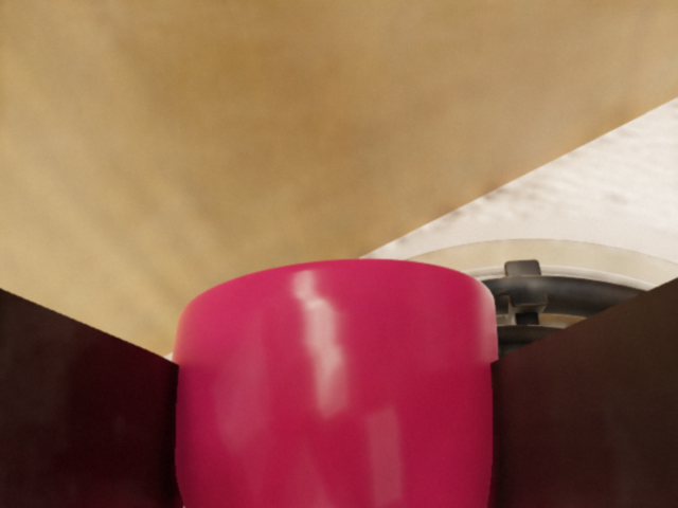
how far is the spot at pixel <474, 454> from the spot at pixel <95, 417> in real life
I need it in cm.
3.7 centimetres
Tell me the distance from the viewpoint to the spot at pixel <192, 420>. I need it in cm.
6.9 centimetres
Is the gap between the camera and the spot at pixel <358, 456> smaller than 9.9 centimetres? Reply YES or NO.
YES
